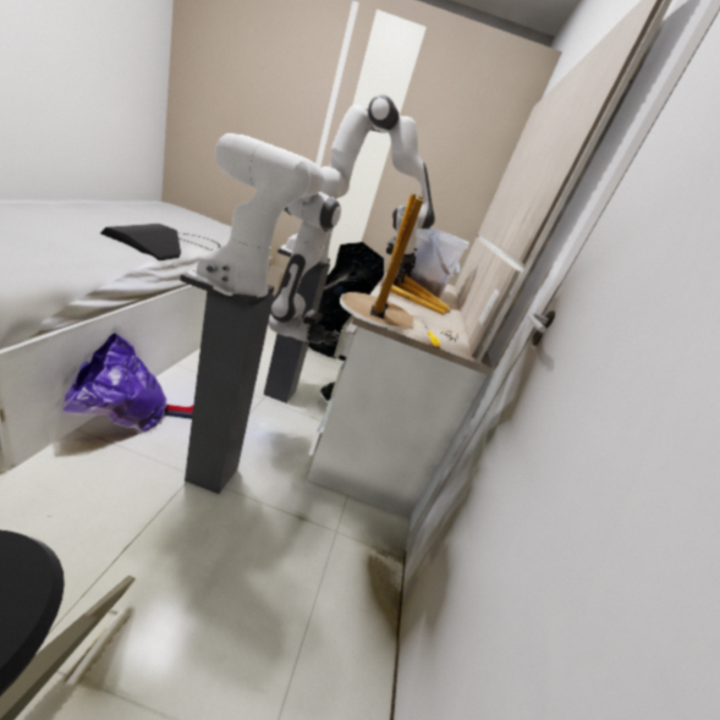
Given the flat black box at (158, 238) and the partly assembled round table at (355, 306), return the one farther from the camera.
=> flat black box
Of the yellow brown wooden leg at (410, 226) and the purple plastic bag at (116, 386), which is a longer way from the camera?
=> purple plastic bag
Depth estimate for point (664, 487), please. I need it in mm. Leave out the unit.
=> 397
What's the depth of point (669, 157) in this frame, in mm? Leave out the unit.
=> 605
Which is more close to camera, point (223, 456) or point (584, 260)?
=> point (584, 260)
